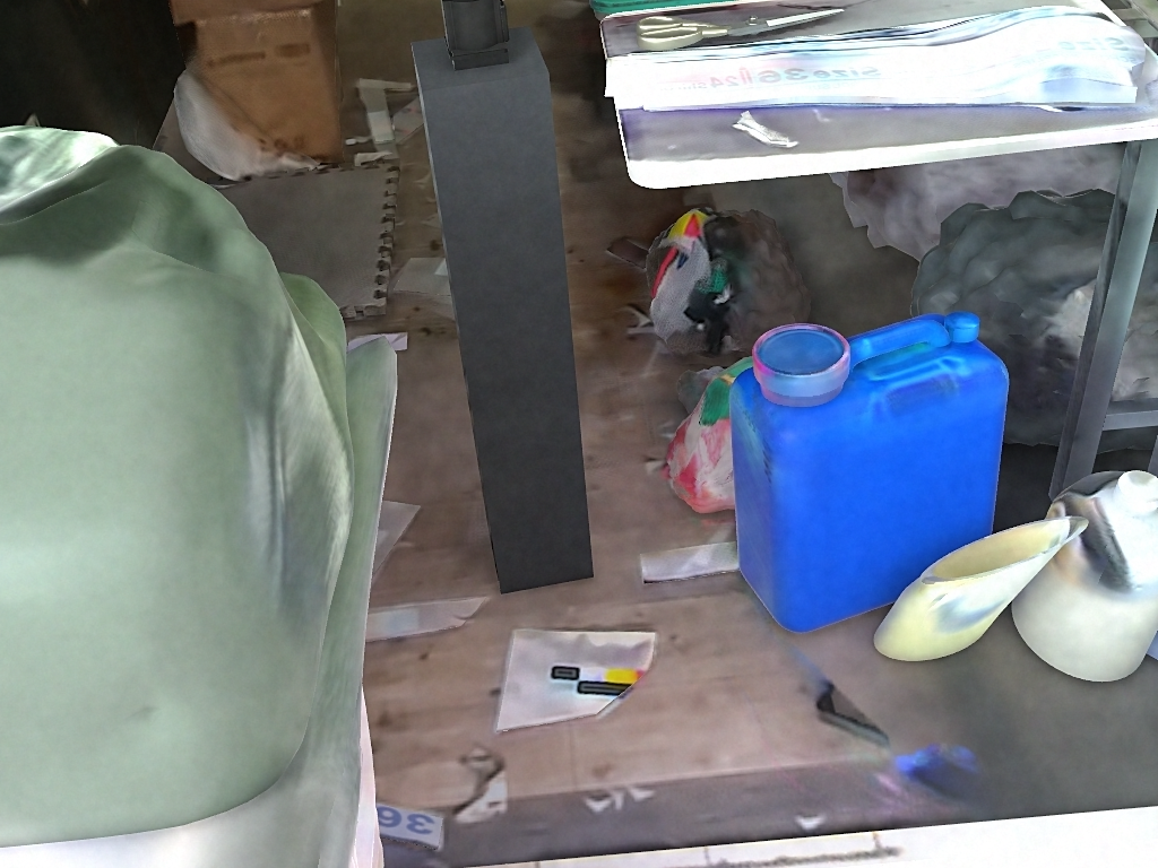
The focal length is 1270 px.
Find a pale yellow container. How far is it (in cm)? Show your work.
Pixel: (935, 602)
Endpoints: (896, 658), (1033, 522)
Size in pixels = √((1033 − 896)² + (658 − 522)²) = 193 px
True size ≈ 26.1 cm
Depth = focal length × true size ÷ size in pixels = 1270 × 26.1 ÷ 193 = 171.7 cm
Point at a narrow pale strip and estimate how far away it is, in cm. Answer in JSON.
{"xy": [376, 630], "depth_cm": 183.6}
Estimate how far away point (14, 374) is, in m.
0.701
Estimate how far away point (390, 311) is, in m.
2.487
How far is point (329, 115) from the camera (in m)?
2.881
